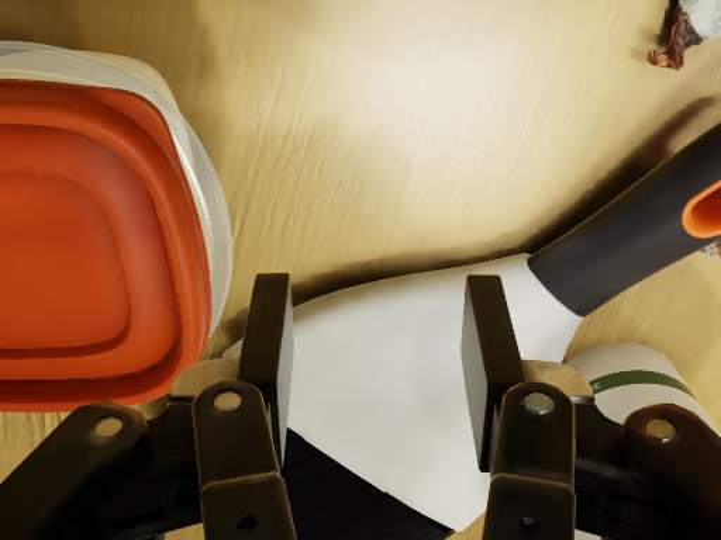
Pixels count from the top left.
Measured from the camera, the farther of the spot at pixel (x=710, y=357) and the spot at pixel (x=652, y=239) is the spot at pixel (x=710, y=357).
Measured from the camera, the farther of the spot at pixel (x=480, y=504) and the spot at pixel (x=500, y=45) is the spot at pixel (x=480, y=504).
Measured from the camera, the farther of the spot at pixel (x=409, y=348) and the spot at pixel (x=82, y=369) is the spot at pixel (x=409, y=348).
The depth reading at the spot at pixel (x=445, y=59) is 31.1 centimeters.
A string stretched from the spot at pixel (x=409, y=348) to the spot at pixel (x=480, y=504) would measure 10.1 centimeters.
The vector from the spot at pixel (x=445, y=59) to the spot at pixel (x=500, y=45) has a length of 2.0 centimeters.
